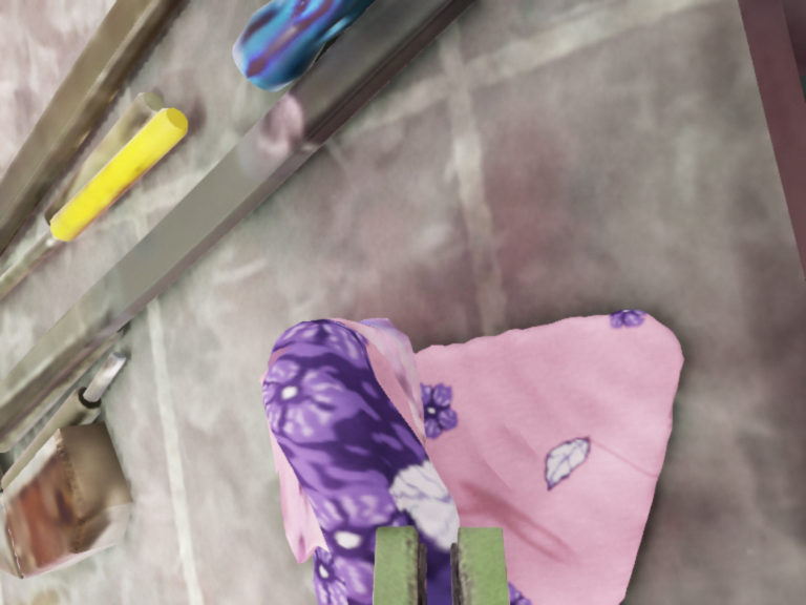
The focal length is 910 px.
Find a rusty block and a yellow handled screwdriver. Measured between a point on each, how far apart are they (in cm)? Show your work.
Rusty block: at (79, 471), depth: about 32.5 cm
Yellow handled screwdriver: at (143, 160), depth: about 29.7 cm
Offset in the image plane: about 11.1 cm
Depth offset = 32.5 - 29.7 = 2.8 cm
Straight-line distance = sqrt(offset in the image plane^2 + depth offset^2) = sqrt(11.1^2 + 2.8^2) = 11.4 cm
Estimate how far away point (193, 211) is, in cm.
28.6
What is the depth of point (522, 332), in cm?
22.0
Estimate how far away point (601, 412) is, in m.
0.206
